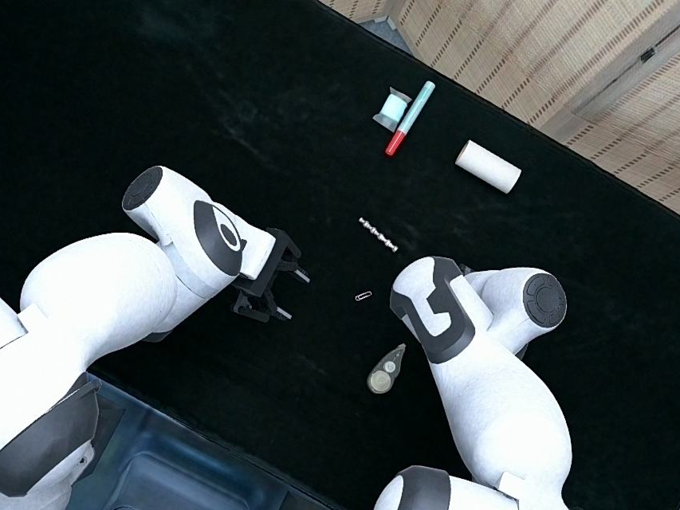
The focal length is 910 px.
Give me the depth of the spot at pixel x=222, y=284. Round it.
Somewhere near 1.1 m.
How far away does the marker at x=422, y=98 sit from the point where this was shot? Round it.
Maybe 1.5 m.
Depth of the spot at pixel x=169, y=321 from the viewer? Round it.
Looks like 1.1 m.
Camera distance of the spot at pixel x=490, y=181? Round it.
About 1.5 m from the camera.
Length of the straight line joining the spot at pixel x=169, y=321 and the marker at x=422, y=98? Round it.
That's roughly 0.6 m.
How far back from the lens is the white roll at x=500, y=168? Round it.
1.5 m or so.
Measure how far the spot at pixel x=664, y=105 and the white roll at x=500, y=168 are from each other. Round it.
They're about 0.4 m apart.
